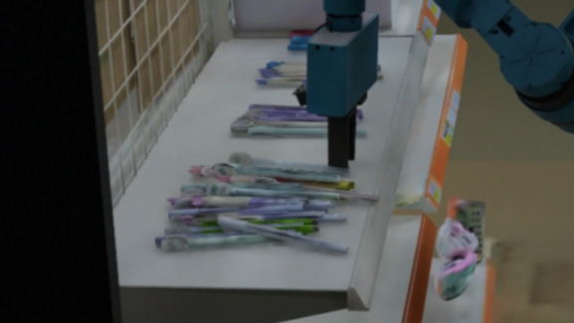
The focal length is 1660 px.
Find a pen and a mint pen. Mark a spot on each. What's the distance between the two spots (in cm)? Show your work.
Pen: pixel (194, 219), depth ≈ 182.1 cm
Mint pen: pixel (166, 244), depth ≈ 175.7 cm
Gap in the image plane ≈ 3.6 cm
Depth gap = 182.1 − 175.7 = 6.4 cm
Straight-line distance = √(gap in the image plane² + depth gap²) = √(3.6² + 6.4²) = 7.3 cm
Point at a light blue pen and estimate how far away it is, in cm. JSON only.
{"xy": [286, 187], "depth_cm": 186.0}
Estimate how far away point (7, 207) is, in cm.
159.9
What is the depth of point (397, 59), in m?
2.374
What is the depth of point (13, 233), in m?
1.608
